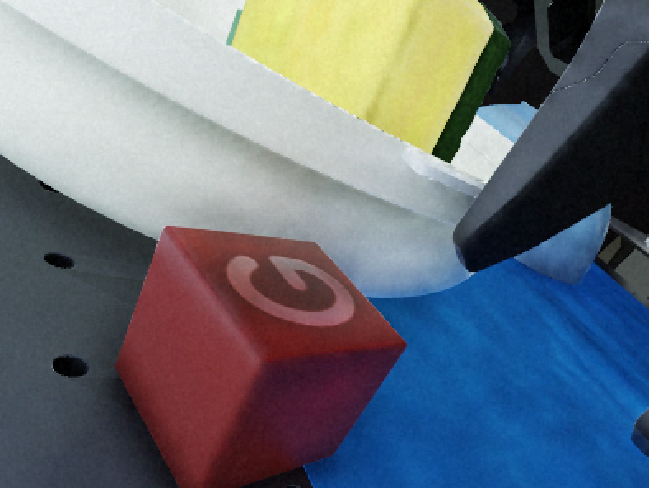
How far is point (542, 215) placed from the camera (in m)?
0.099

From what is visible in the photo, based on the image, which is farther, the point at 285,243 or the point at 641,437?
the point at 285,243

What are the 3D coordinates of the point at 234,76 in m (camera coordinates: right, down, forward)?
(-0.012, -0.024, 0.087)

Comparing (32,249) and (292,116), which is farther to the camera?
(32,249)

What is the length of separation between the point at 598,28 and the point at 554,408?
11.0 centimetres

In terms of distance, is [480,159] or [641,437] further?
[480,159]

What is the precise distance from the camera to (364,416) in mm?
107

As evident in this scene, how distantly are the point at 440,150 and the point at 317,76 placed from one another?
39 mm

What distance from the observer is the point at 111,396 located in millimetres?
88

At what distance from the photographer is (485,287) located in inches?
8.65

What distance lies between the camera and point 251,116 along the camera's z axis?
0.090 meters

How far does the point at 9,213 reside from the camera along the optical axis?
120mm

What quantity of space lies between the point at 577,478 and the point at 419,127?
102 millimetres

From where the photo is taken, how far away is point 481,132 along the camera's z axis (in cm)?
24.6

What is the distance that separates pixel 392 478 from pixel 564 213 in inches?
2.61

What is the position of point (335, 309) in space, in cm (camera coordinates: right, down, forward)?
(0.2, 1.1, 8.1)

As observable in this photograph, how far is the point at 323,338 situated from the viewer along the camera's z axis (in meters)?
0.072
